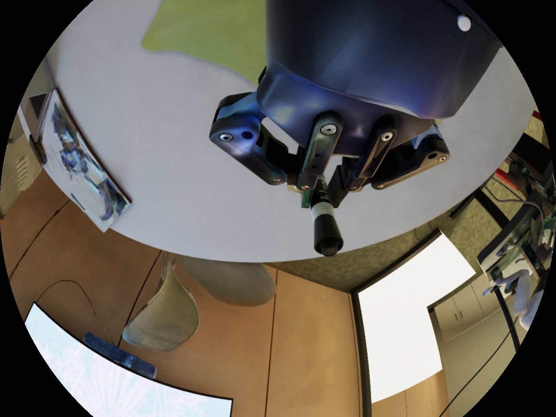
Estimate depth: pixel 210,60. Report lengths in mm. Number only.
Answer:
147
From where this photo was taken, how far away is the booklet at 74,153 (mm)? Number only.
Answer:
203
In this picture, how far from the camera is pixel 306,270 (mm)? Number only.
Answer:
1571
